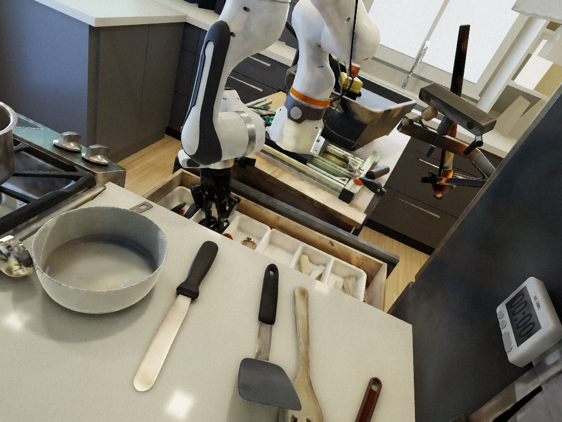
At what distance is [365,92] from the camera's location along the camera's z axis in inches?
55.36

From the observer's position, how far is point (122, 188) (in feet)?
2.408

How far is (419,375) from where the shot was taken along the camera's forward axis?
578 millimetres

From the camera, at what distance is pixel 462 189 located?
2321 mm

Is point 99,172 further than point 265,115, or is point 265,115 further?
point 265,115

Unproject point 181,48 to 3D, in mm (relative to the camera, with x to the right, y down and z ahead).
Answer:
(-673, -1106, 2436)

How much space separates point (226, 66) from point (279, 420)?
55.1 centimetres

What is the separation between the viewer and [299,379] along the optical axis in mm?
511

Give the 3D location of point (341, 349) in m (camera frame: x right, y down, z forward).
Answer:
(0.100, 0.227, 0.590)

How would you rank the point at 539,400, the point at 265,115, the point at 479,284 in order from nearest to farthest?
the point at 539,400
the point at 479,284
the point at 265,115

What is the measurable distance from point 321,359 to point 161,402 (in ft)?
0.801

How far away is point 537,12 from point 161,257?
0.572m

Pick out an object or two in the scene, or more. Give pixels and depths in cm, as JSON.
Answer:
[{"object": "black spatula", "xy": [273, 381], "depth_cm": 46.7}, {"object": "digital timer", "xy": [520, 312], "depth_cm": 37.7}, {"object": "black handled utensil", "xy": [175, 320], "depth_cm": 52.7}, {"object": "open kitchen drawer", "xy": [277, 212], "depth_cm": 97.3}, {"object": "stove", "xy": [18, 219], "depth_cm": 54.4}]

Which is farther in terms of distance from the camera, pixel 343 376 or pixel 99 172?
pixel 99 172

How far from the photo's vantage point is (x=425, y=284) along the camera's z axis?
71.6 cm

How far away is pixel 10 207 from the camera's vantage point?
636 millimetres

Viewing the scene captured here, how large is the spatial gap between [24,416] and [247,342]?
27.5 cm

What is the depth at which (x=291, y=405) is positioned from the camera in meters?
0.417
